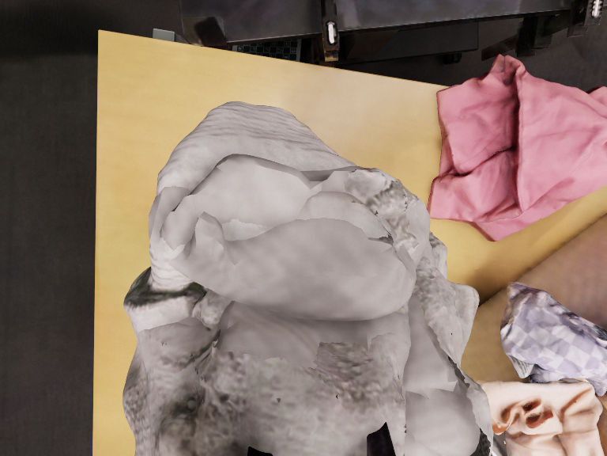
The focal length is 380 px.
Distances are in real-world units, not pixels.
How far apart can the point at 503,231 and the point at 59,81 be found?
127.7cm

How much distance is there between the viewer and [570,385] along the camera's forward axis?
34.2 cm

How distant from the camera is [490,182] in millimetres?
428

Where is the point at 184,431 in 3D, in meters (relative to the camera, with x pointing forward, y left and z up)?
(0.113, 0.035, -0.060)

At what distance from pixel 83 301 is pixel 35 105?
65.7 centimetres

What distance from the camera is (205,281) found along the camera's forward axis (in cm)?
12.9

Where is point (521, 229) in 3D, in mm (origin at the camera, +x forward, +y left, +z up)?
(462, -264, -2)

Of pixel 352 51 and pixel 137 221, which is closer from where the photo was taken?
pixel 137 221

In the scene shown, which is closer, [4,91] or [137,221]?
[137,221]

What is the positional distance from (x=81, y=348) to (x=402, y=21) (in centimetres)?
149.7

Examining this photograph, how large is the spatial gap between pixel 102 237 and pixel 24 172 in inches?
39.10

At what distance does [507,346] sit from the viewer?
1.180 ft

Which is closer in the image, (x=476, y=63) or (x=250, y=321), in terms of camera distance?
(x=250, y=321)

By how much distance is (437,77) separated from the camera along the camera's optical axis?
1129mm

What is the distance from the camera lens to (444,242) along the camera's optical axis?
482 mm

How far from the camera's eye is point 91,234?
1.275m

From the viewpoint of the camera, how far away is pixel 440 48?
1021 mm
